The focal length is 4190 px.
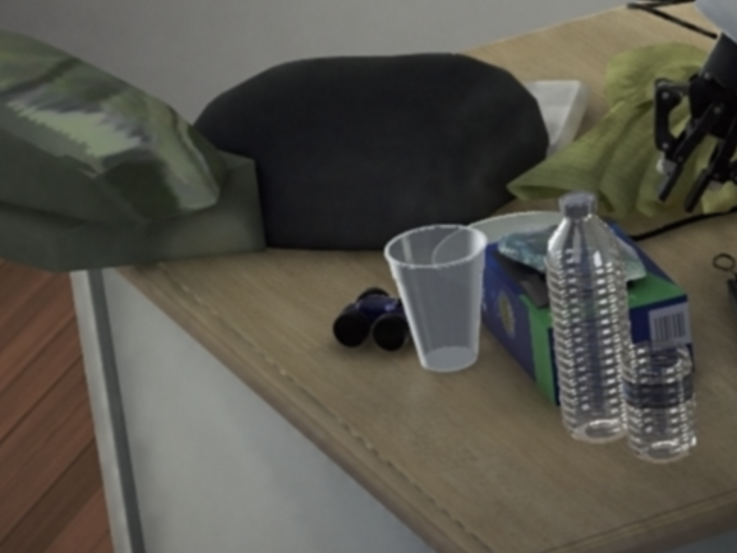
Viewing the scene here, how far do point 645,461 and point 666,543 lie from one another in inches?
4.45

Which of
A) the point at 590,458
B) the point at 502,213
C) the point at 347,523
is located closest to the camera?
the point at 590,458

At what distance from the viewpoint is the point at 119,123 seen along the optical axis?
3831 millimetres

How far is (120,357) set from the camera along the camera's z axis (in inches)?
163.79

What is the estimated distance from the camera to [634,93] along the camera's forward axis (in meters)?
3.987

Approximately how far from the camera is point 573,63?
423.7 centimetres

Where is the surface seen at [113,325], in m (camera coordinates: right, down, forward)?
(-0.253, 0.049, 4.154)

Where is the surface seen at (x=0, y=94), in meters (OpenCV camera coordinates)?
(-0.341, -0.168, 3.880)

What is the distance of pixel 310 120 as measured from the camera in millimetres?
3863

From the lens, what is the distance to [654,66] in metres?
4.043

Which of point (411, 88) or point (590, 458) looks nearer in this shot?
point (590, 458)

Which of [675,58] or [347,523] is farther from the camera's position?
[675,58]

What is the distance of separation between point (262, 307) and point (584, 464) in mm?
468

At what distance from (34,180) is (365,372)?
0.427m

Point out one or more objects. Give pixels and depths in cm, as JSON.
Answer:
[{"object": "plastic cup", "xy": [439, 298], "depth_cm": 356.3}, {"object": "plastic water bottle", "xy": [584, 303], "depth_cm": 338.4}, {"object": "small clear container", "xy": [667, 380], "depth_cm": 336.0}]

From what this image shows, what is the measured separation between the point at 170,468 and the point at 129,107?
0.427 meters

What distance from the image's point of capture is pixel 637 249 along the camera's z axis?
11.854 feet

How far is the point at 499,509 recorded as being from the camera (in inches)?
132.28
